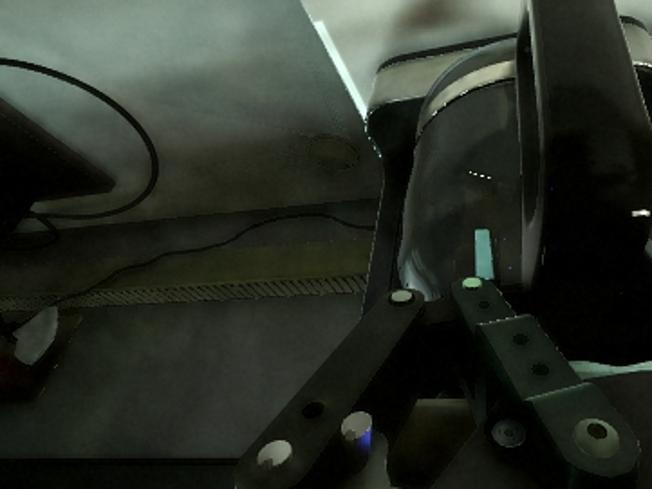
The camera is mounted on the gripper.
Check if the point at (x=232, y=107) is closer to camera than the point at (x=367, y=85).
No
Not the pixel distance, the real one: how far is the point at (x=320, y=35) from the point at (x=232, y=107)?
303 millimetres
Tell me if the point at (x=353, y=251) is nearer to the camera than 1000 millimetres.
Yes
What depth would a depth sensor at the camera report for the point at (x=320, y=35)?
309 millimetres
